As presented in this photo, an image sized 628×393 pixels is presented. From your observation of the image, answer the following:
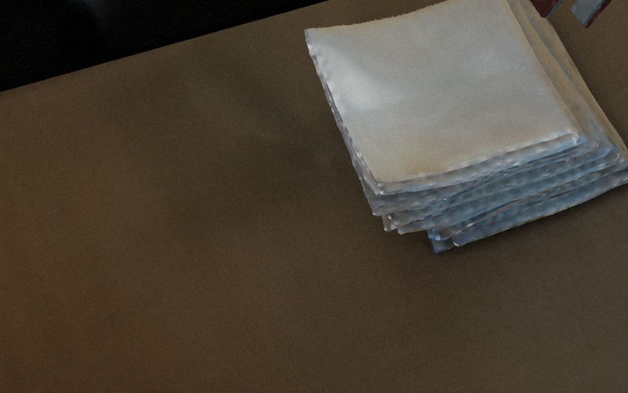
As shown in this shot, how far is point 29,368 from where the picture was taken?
1.742 meters

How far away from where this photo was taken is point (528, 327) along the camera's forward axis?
1747 millimetres

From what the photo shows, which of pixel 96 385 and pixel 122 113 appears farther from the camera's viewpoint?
pixel 122 113

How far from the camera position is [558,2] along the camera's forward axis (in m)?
1.738

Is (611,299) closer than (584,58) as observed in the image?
Yes

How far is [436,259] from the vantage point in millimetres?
1788

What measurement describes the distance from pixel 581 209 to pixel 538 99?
9.6 cm

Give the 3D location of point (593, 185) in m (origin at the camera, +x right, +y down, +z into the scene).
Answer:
(0.204, -0.008, 1.810)

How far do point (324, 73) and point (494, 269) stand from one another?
185mm

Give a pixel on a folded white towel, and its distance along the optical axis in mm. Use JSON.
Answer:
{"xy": [500, 108], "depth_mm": 1763}

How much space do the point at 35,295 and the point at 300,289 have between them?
0.190 m

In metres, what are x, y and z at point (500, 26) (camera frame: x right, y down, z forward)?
(0.136, -0.124, 1.806)

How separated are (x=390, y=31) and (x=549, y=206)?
17.1 cm

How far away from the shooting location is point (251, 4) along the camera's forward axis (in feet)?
6.801

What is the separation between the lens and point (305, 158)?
185.1 centimetres

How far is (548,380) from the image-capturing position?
1.718 meters

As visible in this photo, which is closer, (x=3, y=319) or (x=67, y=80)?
(x=3, y=319)

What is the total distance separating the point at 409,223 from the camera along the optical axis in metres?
1.758
